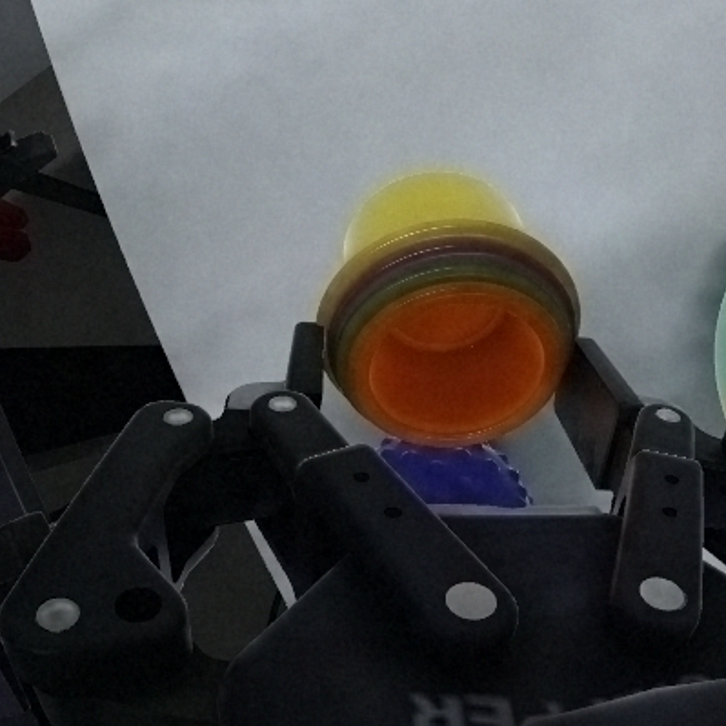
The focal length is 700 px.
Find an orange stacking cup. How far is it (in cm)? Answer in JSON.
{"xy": [479, 390], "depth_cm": 18.0}
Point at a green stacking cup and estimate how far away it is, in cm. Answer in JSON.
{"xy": [412, 284], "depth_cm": 14.4}
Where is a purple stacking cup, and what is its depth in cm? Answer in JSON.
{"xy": [357, 288], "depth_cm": 14.9}
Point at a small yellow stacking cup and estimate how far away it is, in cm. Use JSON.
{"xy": [370, 237], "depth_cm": 16.3}
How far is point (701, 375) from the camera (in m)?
0.309
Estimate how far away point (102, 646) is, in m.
0.071
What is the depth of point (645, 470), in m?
0.105
